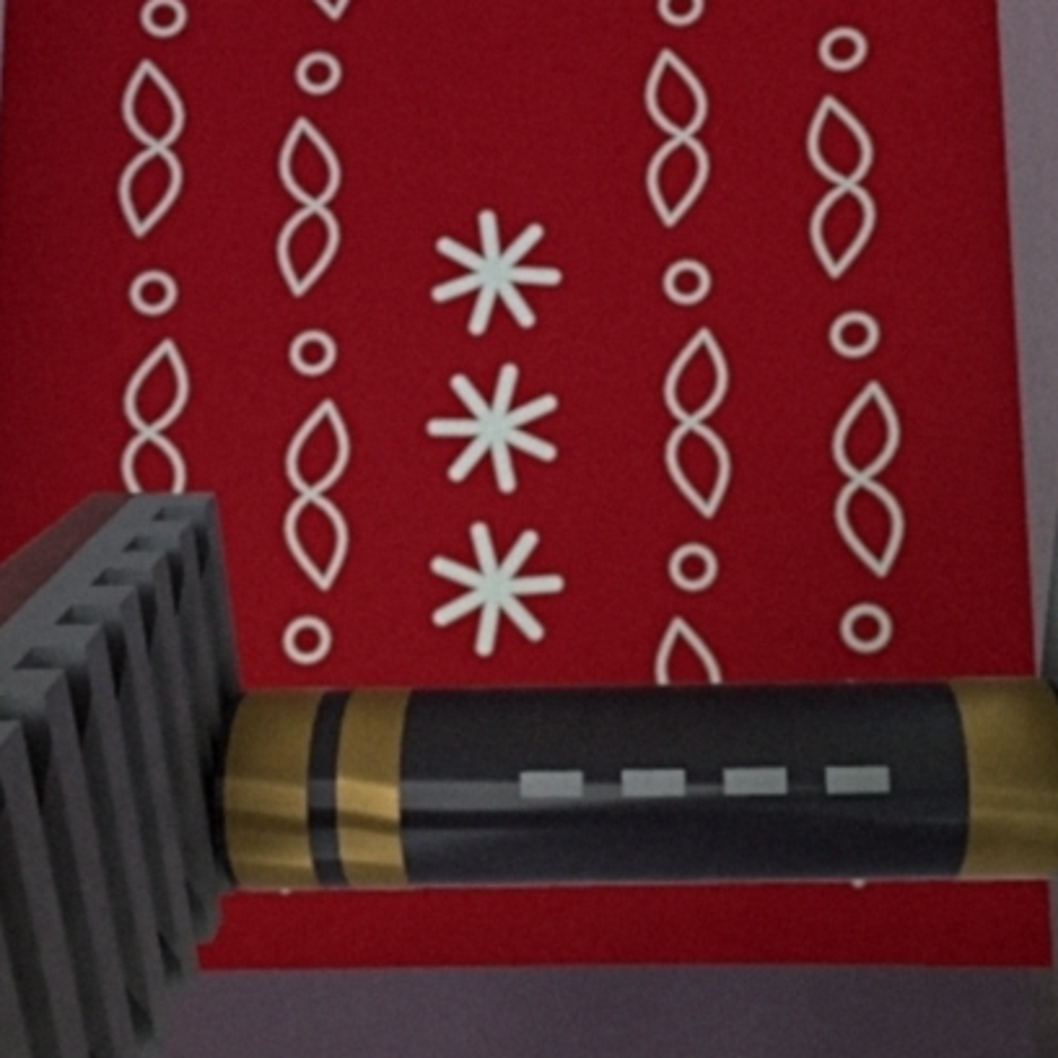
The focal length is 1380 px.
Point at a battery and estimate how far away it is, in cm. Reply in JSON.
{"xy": [641, 787], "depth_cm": 6.8}
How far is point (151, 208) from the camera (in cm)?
26.2
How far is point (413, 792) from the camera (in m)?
0.07
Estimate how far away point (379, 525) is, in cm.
25.4
